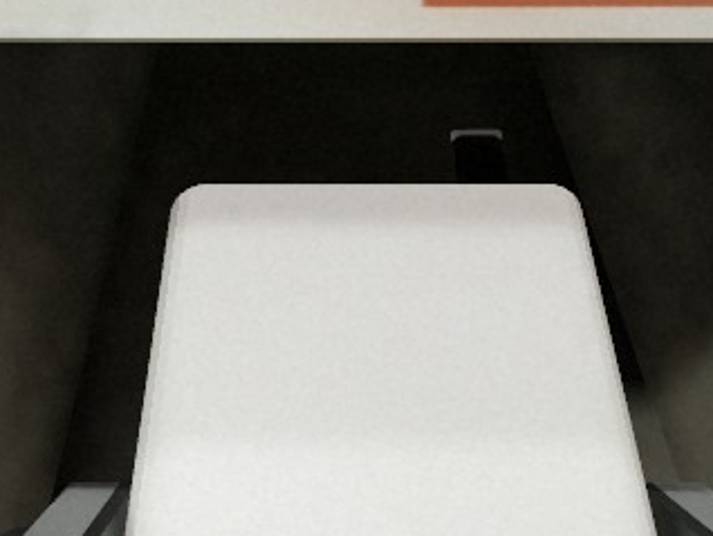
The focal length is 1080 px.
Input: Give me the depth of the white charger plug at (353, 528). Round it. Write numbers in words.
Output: Ten centimetres.
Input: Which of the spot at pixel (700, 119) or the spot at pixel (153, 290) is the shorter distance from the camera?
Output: The spot at pixel (700, 119).
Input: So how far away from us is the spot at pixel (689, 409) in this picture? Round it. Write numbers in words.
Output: Seventeen centimetres.
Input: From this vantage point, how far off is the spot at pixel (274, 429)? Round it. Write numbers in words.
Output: Ten centimetres.
